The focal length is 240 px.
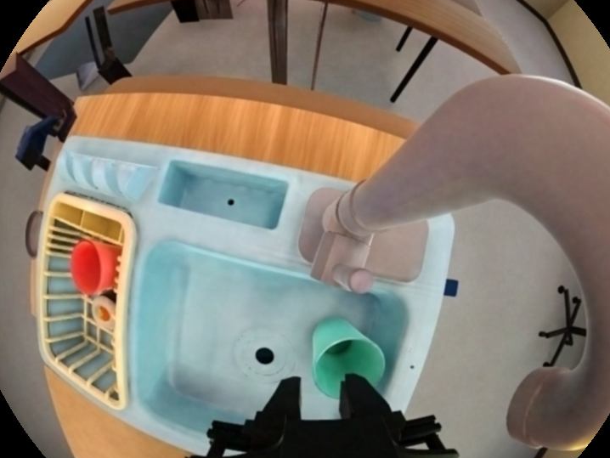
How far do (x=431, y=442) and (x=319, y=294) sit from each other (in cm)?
15.5

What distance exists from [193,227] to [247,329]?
0.353ft

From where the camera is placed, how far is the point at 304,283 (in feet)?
0.682

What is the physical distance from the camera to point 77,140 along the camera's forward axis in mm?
156

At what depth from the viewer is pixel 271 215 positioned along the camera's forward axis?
0.197 meters

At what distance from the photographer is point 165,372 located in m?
0.186

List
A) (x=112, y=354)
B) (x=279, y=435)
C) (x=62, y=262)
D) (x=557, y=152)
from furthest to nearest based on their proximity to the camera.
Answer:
(x=112, y=354)
(x=62, y=262)
(x=279, y=435)
(x=557, y=152)

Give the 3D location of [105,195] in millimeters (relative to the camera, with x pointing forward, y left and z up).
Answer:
(154, 168, 28)

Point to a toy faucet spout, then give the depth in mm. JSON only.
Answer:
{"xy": [516, 139], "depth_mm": 18}

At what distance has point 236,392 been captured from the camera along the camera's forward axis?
19.7 centimetres

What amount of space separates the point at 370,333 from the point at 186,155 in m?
0.221

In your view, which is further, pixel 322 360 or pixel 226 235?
pixel 322 360

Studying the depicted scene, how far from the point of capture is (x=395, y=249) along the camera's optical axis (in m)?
0.150

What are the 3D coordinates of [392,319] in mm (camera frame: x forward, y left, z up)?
(180, -72, -74)

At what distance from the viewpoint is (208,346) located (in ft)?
0.656

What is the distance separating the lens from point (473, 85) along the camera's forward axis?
2.4 centimetres

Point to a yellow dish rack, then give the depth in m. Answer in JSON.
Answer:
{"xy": [123, 227], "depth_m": 0.145}

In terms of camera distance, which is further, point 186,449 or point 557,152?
point 186,449

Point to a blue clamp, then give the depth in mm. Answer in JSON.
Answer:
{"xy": [62, 132], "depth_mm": 228}

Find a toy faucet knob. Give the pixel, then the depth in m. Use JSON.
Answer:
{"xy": [335, 262], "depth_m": 0.108}

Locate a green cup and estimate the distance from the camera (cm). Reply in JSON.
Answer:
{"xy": [328, 374], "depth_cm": 16.5}

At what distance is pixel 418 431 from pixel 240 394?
189 mm
